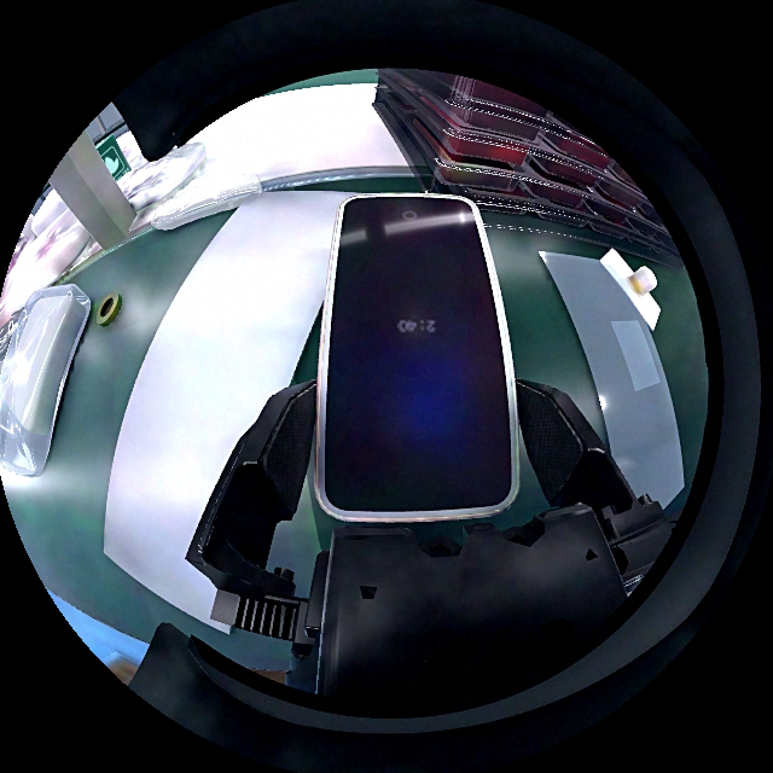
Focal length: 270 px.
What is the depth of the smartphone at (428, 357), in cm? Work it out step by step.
Real span ≈ 7.6 cm
Endpoints: (318, 357), (511, 357)
Span in the image = 511 - 318 = 193 px
Depth = focal length × real span / span in the image = 270 × 7.6 / 193 = 10.6 cm
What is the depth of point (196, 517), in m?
0.112
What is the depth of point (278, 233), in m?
0.168
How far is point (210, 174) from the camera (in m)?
0.195
